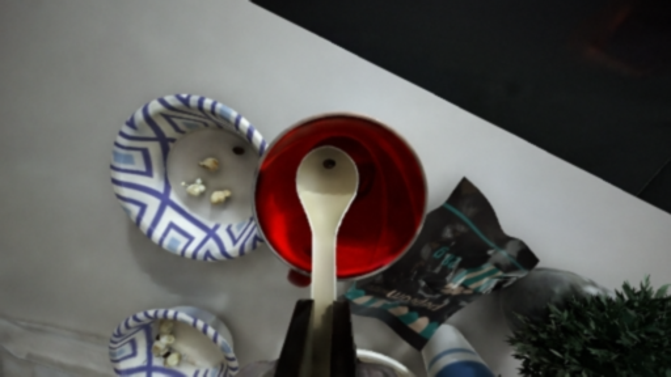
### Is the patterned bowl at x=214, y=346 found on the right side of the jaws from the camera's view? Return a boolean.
false

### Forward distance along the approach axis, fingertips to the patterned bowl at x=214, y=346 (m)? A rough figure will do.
0.17 m

